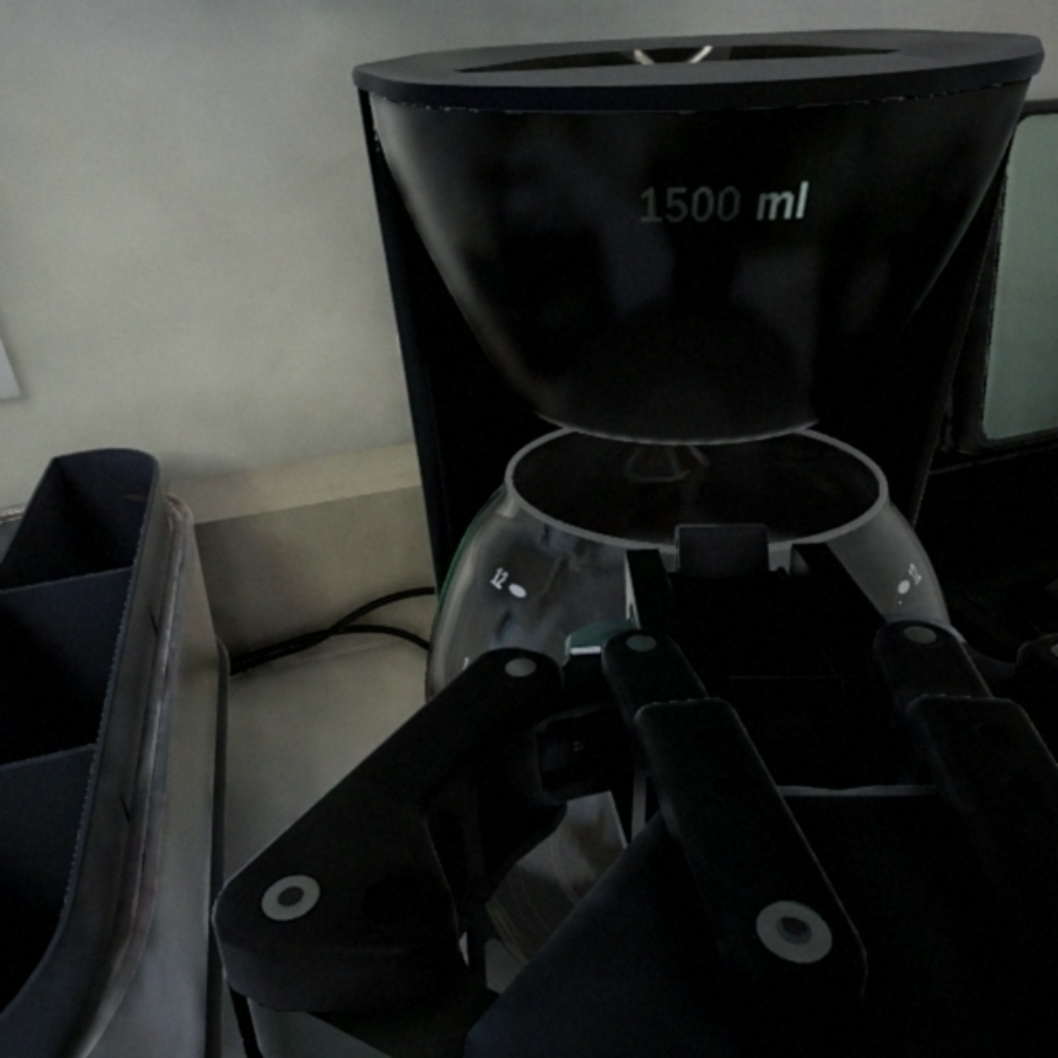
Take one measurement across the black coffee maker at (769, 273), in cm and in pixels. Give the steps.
Actual size ≈ 19.2 cm
Edges: (396, 332), (988, 240)
Apparent size = √((988 - 396)² + (332 - 240)²) = 599 px
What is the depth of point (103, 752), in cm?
21.2
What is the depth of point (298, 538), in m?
0.455
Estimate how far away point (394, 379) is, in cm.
49.4
